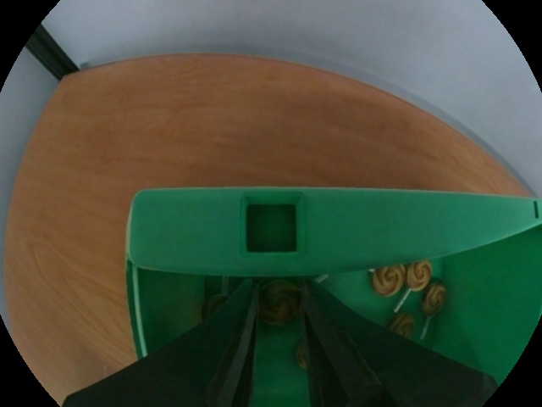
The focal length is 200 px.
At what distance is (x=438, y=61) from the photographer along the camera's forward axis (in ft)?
0.33

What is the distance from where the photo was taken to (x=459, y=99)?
0.404ft

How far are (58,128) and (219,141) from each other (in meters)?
0.19

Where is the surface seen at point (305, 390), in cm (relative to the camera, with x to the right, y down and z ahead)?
(1.9, 10.3, 7.6)

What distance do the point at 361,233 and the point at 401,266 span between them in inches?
3.70

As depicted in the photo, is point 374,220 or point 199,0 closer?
point 374,220

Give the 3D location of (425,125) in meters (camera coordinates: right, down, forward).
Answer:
(0.123, -0.062, 0.119)

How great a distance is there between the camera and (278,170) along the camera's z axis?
0.347ft

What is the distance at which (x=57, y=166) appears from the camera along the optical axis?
10.2 cm

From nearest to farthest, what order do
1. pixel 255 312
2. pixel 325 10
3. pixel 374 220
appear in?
pixel 374 220 < pixel 255 312 < pixel 325 10

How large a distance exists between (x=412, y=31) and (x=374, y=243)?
0.18 meters

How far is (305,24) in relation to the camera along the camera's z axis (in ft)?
0.39

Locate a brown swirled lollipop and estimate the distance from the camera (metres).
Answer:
(423, 270), 0.086 metres

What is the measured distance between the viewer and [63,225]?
9.4cm

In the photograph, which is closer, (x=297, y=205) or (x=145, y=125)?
(x=297, y=205)

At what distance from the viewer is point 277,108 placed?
4.49 inches

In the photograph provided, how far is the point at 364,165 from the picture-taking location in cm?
10.9
